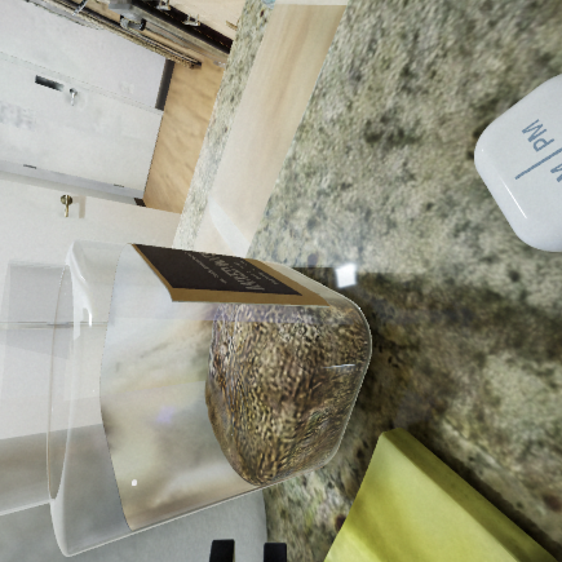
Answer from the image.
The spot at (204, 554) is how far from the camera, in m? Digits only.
0.226
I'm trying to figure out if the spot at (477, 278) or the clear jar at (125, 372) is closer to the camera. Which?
clear jar at (125, 372)
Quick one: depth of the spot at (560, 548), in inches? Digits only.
5.0
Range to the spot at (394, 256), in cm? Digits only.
19.0
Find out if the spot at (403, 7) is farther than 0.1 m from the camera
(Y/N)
Y.
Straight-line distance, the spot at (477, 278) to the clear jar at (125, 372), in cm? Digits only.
15.0
